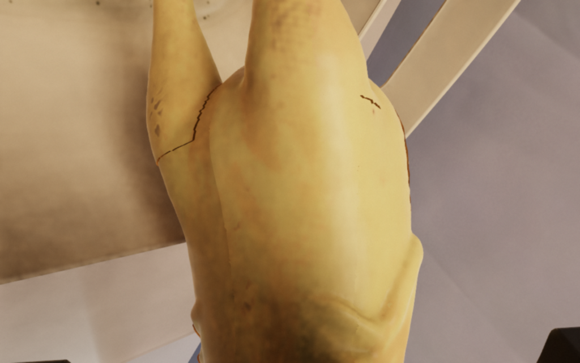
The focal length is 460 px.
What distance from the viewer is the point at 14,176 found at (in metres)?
0.165

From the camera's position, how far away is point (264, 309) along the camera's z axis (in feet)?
0.403

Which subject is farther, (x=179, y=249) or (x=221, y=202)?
(x=179, y=249)

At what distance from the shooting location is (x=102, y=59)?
225 mm

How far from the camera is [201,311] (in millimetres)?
145

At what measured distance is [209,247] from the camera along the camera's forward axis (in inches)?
5.49

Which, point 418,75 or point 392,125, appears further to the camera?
point 418,75

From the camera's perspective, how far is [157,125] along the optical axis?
5.99 inches

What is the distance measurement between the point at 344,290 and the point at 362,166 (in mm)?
32

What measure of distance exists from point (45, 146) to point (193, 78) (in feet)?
0.234

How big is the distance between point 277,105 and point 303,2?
27 millimetres

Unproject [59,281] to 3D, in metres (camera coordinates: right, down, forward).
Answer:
(-0.215, 0.093, 0.434)

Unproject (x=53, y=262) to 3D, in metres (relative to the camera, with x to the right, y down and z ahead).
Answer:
(-0.078, 0.027, 0.154)

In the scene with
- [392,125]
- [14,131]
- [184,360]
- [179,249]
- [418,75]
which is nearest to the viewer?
[392,125]

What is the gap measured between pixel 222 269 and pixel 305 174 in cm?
4.0

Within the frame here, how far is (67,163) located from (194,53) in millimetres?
69

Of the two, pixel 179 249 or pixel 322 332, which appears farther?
pixel 179 249

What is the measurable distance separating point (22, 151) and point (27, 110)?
0.071 ft

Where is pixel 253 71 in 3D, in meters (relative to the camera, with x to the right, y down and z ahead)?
(-0.010, -0.029, 0.121)

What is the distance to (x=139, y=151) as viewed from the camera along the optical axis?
7.91 inches

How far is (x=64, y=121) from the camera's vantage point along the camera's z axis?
191 mm

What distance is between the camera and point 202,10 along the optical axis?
28.1 centimetres

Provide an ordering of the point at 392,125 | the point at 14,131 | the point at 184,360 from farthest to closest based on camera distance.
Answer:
the point at 184,360 > the point at 14,131 > the point at 392,125
